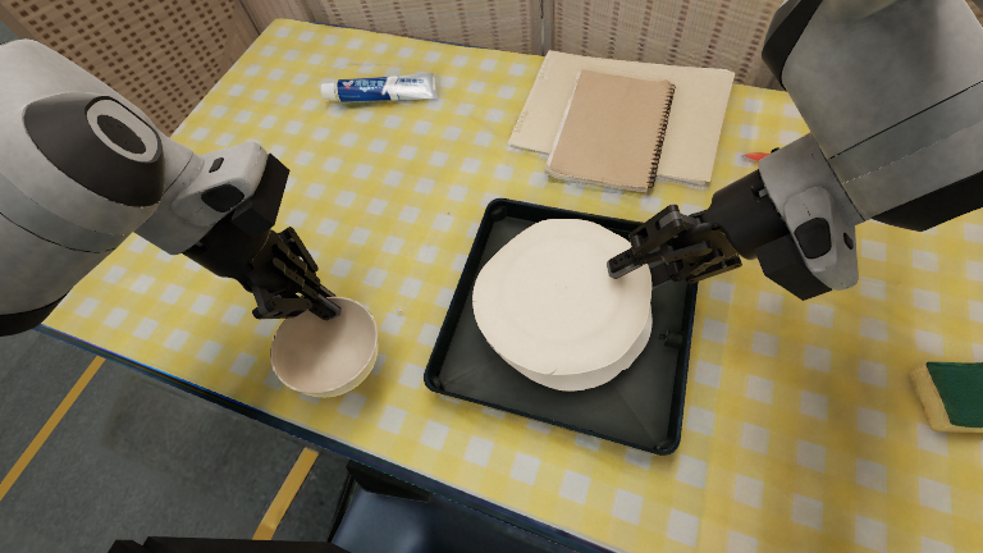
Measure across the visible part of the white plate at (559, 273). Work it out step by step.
Physical span ≈ 20.1 cm
Opposite edges: (505, 358), (624, 239)
Apparent span = √((624 - 505)² + (358 - 239)²) = 168 px
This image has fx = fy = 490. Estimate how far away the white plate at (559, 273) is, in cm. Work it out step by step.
Distance from the camera = focal length × physical span / apparent span = 490 × 20.1 / 168 = 58.6 cm
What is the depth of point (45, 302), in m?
0.346
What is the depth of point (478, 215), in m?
0.702
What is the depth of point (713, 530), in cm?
47.9
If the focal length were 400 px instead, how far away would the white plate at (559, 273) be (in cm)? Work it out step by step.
Distance from the camera = focal length × physical span / apparent span = 400 × 20.1 / 168 = 47.9 cm
